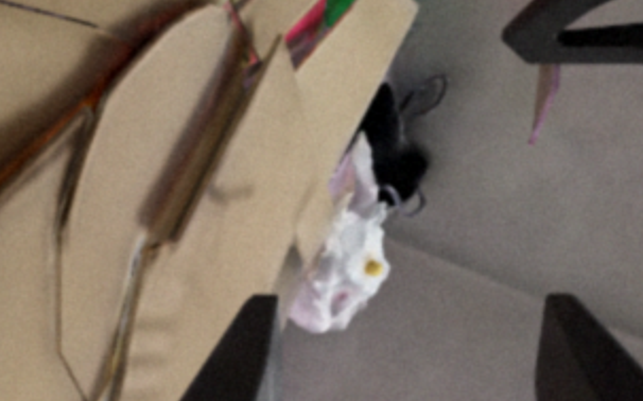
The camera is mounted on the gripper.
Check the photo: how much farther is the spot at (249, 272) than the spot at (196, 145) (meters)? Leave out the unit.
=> 0.072
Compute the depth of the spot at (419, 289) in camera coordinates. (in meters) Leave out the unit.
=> 0.840
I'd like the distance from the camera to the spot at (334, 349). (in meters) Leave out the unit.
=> 0.816
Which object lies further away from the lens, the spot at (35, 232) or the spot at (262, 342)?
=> spot at (35, 232)
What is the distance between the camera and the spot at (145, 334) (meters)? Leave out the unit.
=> 0.468
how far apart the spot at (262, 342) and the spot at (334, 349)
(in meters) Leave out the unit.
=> 0.715
